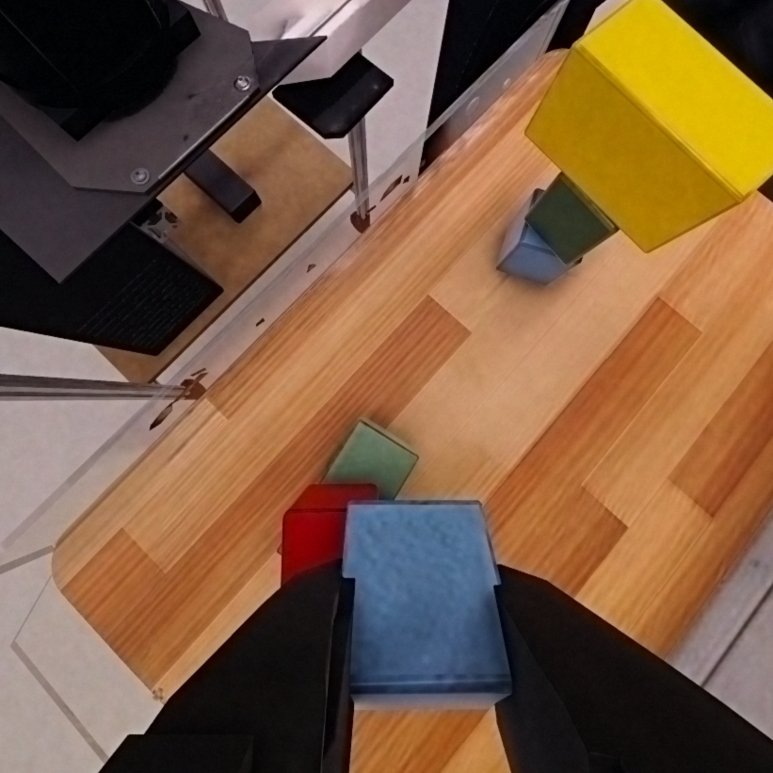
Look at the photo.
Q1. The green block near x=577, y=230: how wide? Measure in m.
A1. 0.028m

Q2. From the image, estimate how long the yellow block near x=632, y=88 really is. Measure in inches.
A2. 2.3in

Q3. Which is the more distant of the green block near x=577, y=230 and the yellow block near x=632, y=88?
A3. the green block

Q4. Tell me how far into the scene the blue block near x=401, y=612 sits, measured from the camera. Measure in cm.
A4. 5.2cm

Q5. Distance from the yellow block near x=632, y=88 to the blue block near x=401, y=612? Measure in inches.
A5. 5.1in

